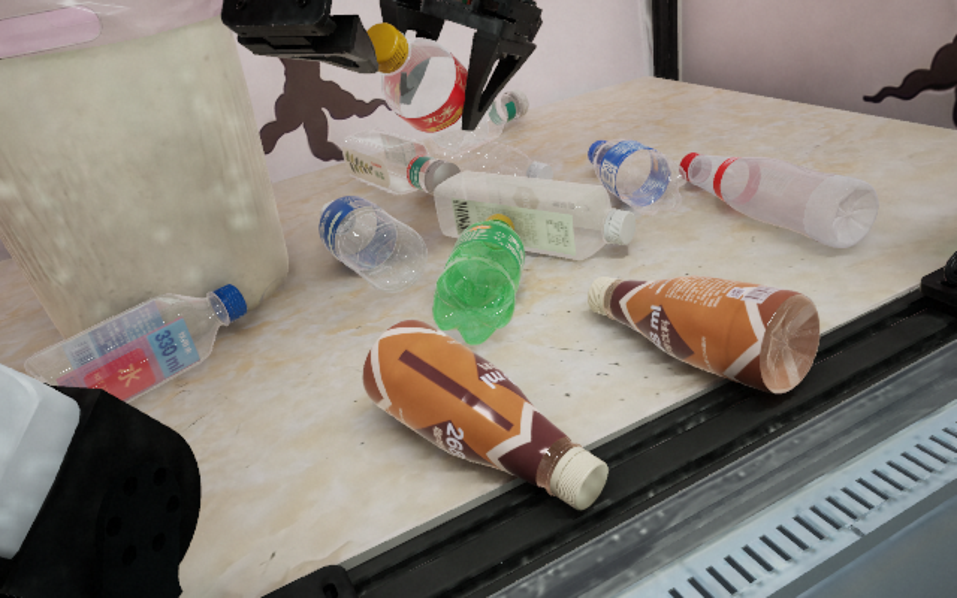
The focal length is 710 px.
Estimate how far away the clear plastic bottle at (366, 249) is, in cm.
62.4
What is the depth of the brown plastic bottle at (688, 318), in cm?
47.0
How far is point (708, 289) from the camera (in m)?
0.437
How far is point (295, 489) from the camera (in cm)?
42.4
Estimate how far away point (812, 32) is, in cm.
96.7
